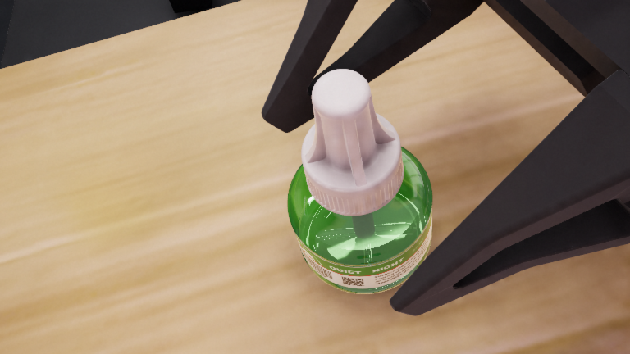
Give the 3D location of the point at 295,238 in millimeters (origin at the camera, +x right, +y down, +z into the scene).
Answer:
(-7, 22, 256)

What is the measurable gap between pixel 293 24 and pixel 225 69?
3.5 centimetres

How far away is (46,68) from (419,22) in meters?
0.176

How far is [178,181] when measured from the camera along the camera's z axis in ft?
0.905

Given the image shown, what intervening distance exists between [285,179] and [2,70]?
146 mm

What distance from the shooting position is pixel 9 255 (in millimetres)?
269

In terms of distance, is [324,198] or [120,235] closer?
[324,198]

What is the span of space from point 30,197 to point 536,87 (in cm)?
20.2

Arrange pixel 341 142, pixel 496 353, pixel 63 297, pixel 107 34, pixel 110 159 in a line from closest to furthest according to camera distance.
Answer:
pixel 341 142, pixel 496 353, pixel 63 297, pixel 110 159, pixel 107 34

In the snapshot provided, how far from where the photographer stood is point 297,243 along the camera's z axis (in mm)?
255

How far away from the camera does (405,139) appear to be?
0.890 ft

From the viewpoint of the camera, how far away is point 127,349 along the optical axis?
0.800ft

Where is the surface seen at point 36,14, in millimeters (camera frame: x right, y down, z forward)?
(-374, -219, 961)

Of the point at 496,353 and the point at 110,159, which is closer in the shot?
the point at 496,353

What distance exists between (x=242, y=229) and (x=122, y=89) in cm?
8.9

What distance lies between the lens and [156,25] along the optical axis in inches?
12.60

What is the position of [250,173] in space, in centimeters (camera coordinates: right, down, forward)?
(-2.5, -0.1, 27.3)

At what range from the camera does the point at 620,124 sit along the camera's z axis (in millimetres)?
139

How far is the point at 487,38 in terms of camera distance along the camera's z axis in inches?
11.43

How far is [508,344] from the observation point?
0.227 m

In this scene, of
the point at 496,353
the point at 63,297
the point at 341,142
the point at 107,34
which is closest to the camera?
the point at 341,142

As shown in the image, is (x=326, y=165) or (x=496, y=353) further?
(x=496, y=353)

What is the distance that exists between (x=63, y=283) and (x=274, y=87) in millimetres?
113
